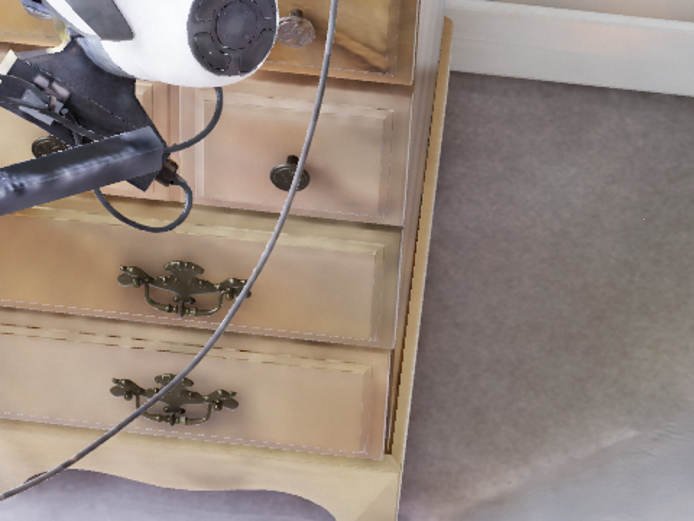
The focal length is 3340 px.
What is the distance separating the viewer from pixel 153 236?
2640 mm

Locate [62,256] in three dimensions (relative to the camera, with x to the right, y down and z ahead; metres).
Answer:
(-0.227, -0.003, 2.673)

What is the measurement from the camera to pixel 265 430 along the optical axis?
2.822 meters

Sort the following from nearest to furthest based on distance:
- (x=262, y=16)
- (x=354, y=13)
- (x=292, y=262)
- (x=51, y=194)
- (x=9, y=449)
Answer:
1. (x=51, y=194)
2. (x=262, y=16)
3. (x=354, y=13)
4. (x=292, y=262)
5. (x=9, y=449)

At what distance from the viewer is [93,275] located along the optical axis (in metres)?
2.687

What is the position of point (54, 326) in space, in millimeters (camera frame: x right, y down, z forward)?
(-242, 54, 2755)

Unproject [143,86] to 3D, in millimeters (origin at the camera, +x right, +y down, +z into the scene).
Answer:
(-153, -131, 2515)

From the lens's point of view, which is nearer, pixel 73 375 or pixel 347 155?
pixel 347 155

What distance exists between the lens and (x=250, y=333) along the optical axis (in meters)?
2.744

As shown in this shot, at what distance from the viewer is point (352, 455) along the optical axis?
112.07 inches

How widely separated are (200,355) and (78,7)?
0.237m

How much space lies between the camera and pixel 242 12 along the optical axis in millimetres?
2117

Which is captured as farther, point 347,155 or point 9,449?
point 9,449

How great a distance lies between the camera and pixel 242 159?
2.561 metres

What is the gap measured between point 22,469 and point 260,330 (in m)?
0.317

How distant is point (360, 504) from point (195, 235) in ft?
1.256

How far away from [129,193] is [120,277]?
9.3 centimetres

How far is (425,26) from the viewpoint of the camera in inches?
103.64

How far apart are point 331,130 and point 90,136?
312mm

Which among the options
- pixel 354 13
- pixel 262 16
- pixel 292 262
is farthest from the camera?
pixel 292 262

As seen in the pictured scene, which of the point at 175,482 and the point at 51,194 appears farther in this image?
the point at 175,482

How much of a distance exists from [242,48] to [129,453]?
0.832 m

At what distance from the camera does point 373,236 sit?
103.14 inches
